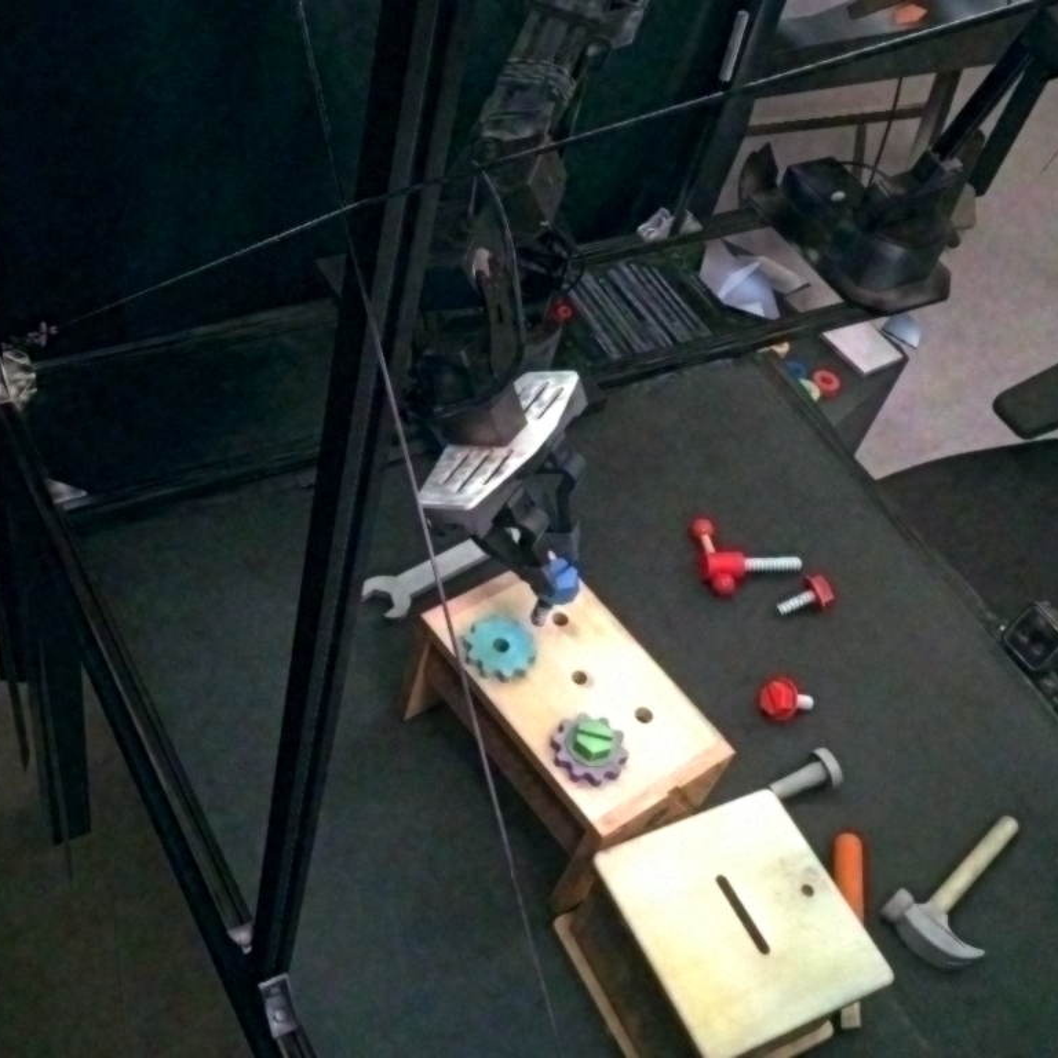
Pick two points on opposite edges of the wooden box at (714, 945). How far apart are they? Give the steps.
Physical span: about 18.6 cm
Edge pixels: (595, 1011), (832, 880)
Span in the image = sqrt((832 - 595)^2 + (1011 - 880)^2) = 271 px
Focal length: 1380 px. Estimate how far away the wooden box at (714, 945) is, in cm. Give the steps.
Depth = focal length * physical span / span in the image = 1380 * 18.6 / 271 = 94.7 cm
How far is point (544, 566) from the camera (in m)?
0.89
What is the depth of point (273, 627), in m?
1.13
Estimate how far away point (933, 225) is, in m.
1.49
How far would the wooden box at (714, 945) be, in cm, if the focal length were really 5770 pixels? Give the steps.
Depth = focal length * physical span / span in the image = 5770 * 18.6 / 271 = 396.0 cm
